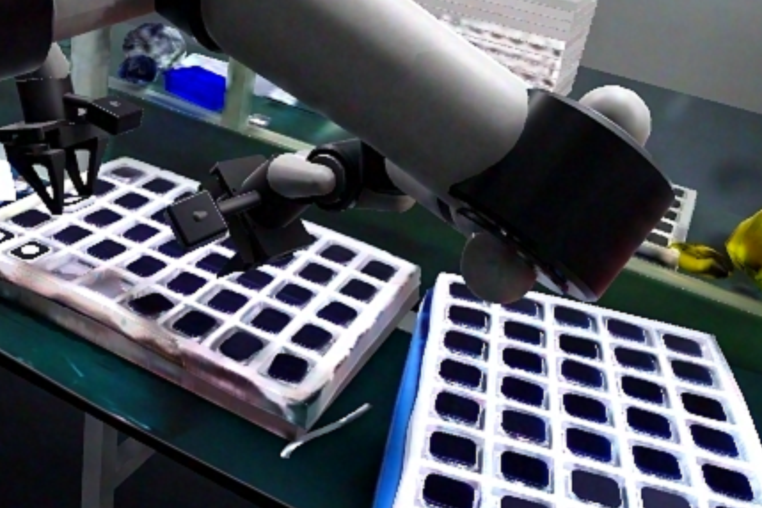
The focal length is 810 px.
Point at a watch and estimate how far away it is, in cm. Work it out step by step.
Location: (590, 405)
Endpoints: (561, 402), (607, 414)
Apparent size = √((607 − 561)² + (414 − 402)²) = 48 px
Real size ≈ 4.5 cm
Distance from the camera = focal length × real size / apparent size = 810 × 4.5 / 48 = 75.9 cm
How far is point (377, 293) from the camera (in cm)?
98.4
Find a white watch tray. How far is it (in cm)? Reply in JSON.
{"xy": [80, 286], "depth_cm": 88.9}
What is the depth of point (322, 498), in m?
0.747
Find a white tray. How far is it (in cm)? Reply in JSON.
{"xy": [418, 425], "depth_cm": 74.2}
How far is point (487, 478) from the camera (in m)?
0.695
